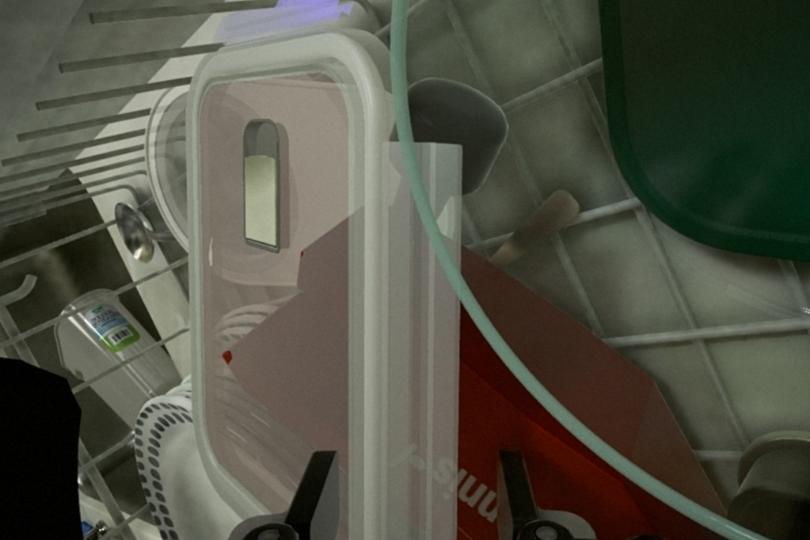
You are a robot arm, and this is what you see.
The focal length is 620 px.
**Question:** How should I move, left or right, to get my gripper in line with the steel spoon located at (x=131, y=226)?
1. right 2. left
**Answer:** 2. left

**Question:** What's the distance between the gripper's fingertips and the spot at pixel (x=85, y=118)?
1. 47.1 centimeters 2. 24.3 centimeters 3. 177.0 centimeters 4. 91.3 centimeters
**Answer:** 2. 24.3 centimeters

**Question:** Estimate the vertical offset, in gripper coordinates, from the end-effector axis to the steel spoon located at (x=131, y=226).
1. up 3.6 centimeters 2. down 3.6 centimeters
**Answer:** 1. up 3.6 centimeters

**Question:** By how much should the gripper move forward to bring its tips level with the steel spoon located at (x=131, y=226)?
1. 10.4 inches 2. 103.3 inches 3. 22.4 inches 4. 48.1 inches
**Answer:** 1. 10.4 inches

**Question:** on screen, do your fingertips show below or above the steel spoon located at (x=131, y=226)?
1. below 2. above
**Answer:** 1. below

